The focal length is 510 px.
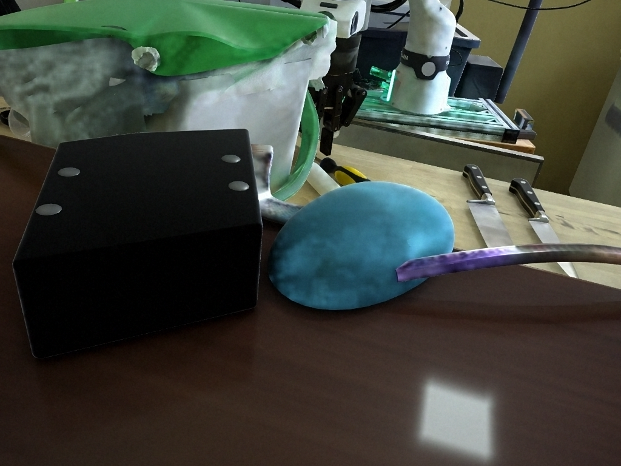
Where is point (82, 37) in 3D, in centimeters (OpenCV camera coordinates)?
(-14.1, -12.1, 31.4)

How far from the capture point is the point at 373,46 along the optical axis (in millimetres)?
1444

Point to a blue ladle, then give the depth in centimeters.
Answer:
(370,262), 21.6 centimeters

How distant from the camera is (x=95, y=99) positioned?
13.12 inches

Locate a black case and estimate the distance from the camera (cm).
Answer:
(83, 243), 16.5 cm

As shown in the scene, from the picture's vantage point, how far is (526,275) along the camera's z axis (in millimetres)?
255

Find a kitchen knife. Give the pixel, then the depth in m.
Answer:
(487, 218), 0.644 m

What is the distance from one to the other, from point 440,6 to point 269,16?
0.925m

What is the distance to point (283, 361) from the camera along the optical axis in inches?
7.32

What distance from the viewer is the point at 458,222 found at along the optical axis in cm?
64.6

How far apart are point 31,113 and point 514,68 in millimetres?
1484

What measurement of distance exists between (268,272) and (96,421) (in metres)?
0.096

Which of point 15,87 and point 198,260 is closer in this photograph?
point 198,260

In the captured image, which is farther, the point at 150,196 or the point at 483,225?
the point at 483,225

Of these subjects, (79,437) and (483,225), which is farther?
(483,225)

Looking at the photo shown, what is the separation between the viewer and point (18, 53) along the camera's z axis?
0.345 meters

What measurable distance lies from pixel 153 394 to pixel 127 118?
0.221 metres

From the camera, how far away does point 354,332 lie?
204mm

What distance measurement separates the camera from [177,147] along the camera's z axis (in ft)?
0.794

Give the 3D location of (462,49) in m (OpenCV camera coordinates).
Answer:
(0.432, -0.521, 1.439)
